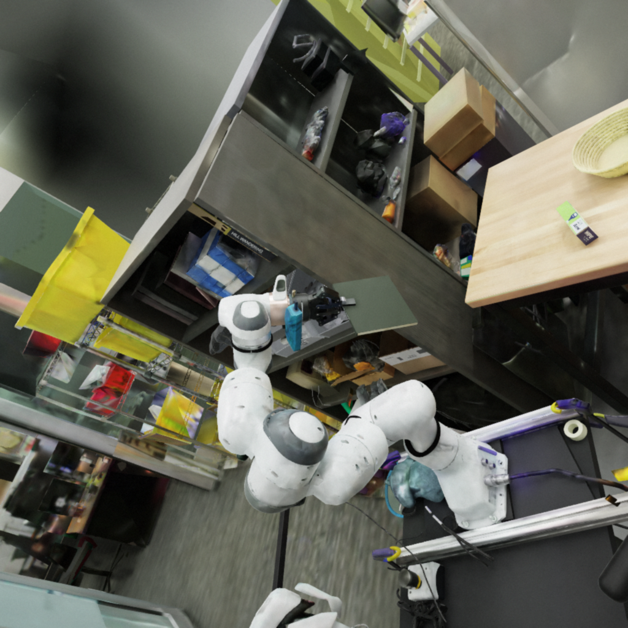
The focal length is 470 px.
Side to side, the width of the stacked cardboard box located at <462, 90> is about 1.2 feet.
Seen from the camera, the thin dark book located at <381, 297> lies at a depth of 4.2 feet.
